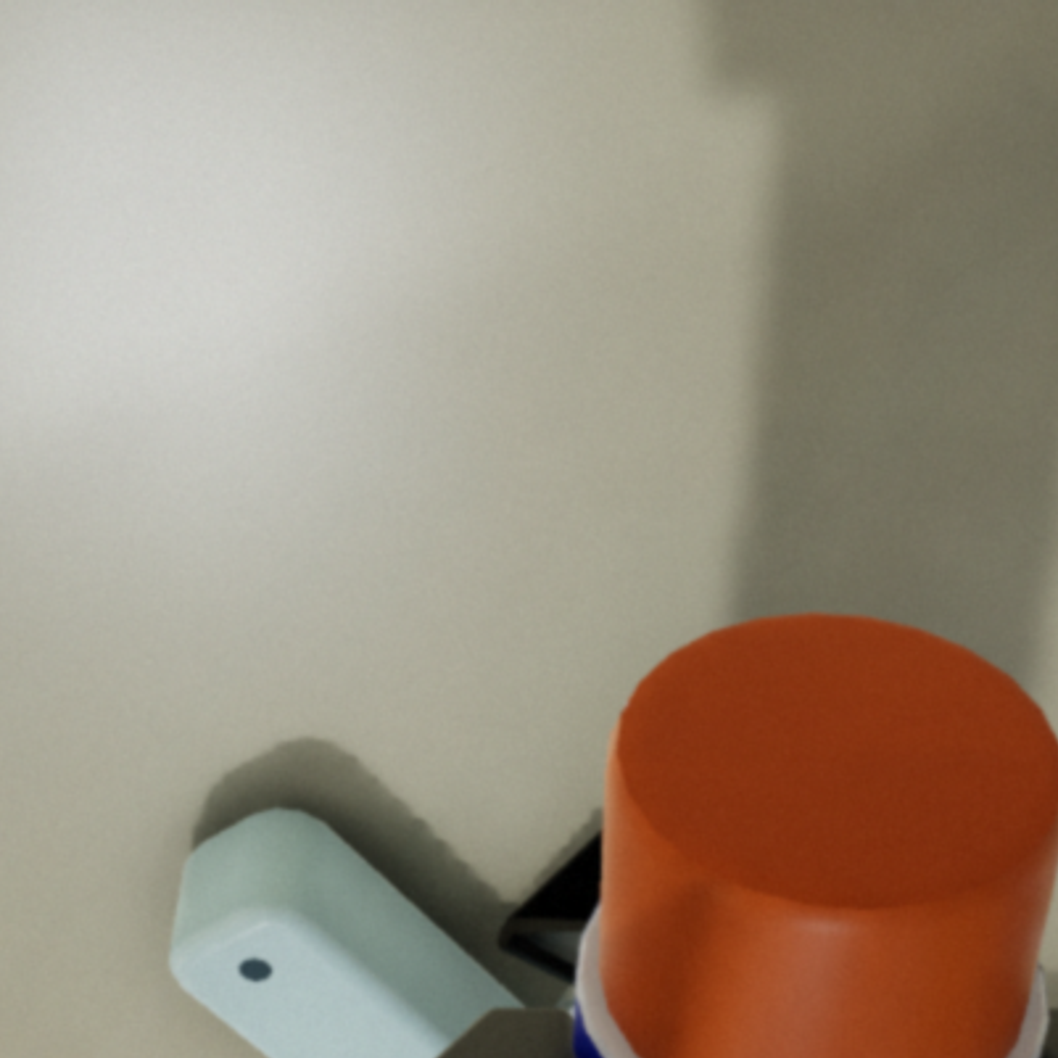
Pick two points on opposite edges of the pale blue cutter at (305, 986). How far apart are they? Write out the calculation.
Actual span ≈ 1.6 cm
Edges: (253, 1044), (395, 889)
Span in the image = √((395 − 253)² + (1044 − 889)²) = 210 px
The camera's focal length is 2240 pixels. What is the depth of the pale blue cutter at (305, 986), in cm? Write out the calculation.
Distance = focal length × actual span / span in the image = 2240 × 1.6 / 210 = 17.1 cm
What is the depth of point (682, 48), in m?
0.129
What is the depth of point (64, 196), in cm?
13.5
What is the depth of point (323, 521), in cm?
15.1
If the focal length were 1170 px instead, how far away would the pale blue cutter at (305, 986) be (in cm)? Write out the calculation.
Distance = focal length × actual span / span in the image = 1170 × 1.6 / 210 = 8.9 cm
